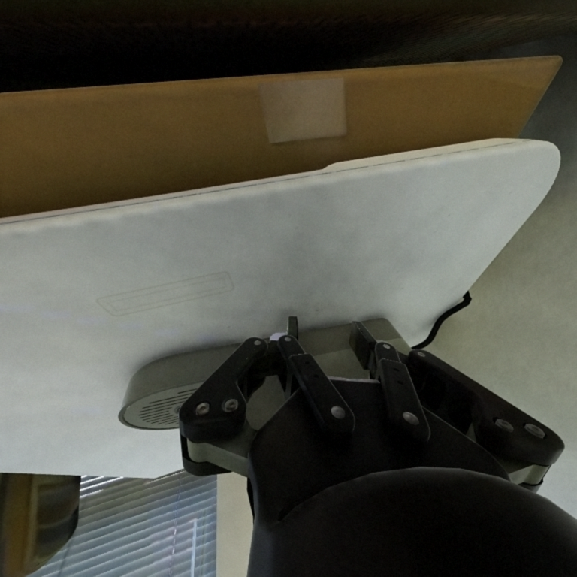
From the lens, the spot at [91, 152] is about 10 centimeters away.
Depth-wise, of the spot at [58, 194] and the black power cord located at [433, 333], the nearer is the spot at [58, 194].
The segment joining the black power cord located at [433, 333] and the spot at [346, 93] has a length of 28 centimeters.
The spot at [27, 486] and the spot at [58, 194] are 66 centimeters apart.
